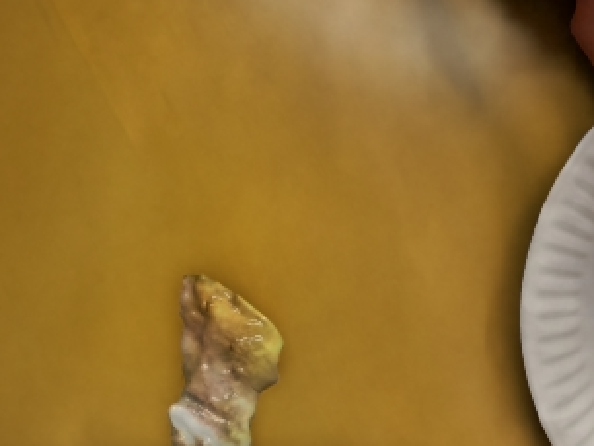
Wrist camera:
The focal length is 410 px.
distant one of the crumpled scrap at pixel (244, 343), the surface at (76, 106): the surface at (76, 106)
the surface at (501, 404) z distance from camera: 0.163 m
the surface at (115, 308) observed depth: 0.194 m
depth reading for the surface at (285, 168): 0.184 m
